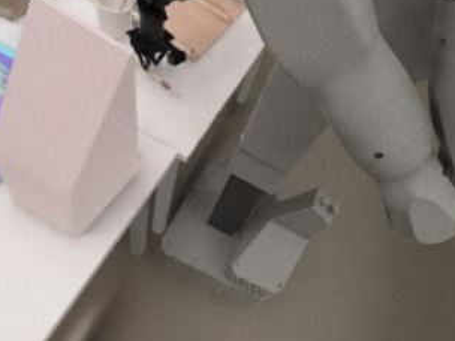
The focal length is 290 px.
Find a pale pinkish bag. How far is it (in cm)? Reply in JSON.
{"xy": [47, 130], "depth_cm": 45.5}
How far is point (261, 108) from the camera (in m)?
0.638
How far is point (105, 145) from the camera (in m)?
0.498
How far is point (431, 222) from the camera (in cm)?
41.6
